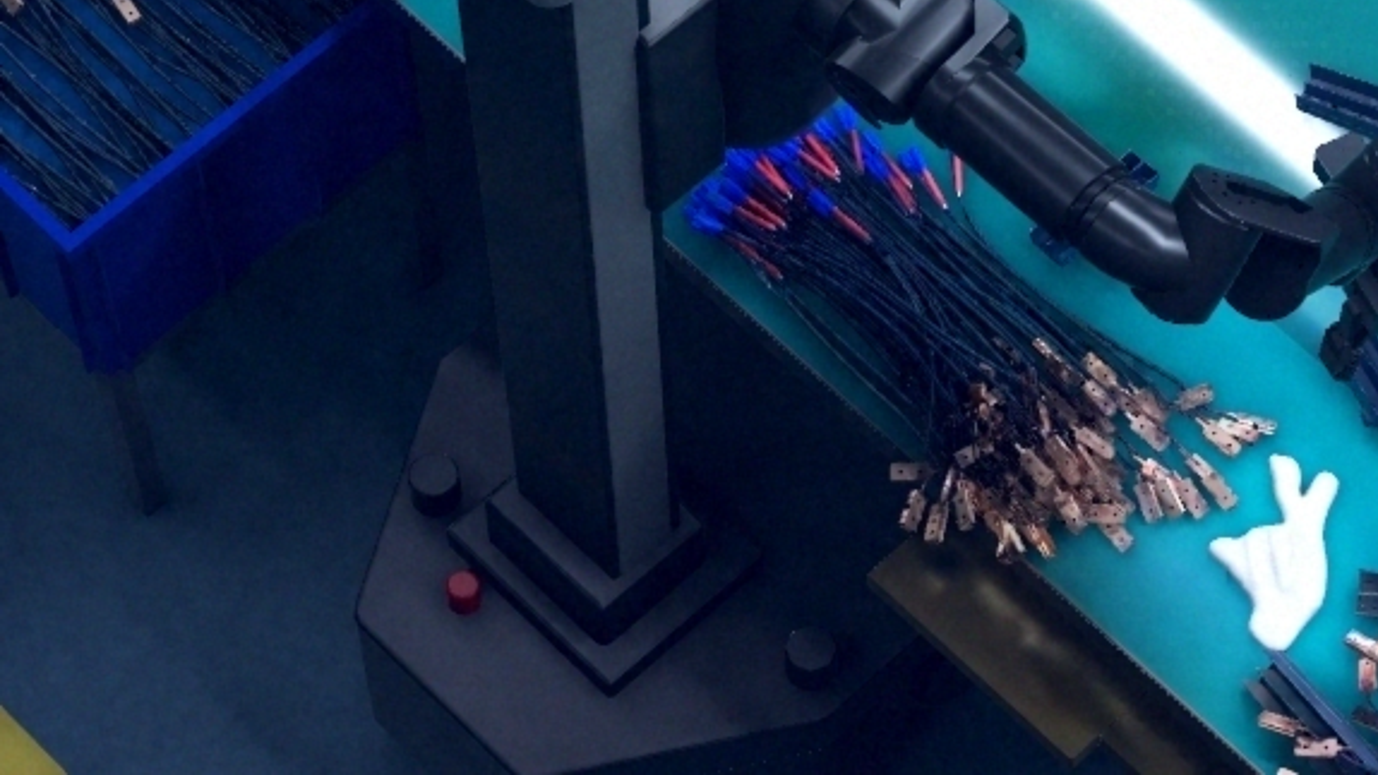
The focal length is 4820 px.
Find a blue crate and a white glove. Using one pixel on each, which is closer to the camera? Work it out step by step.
Blue crate: pixel (183, 250), depth ≈ 494.7 cm
White glove: pixel (1275, 562), depth ≈ 437.7 cm
Depths: 437.7 < 494.7
Answer: white glove
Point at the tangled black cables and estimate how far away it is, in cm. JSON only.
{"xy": [1098, 409], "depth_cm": 442.8}
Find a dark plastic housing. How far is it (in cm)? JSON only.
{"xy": [1371, 392], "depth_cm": 447.9}
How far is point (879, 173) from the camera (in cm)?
458.6
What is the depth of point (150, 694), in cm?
518.2
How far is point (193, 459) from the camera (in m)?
5.323
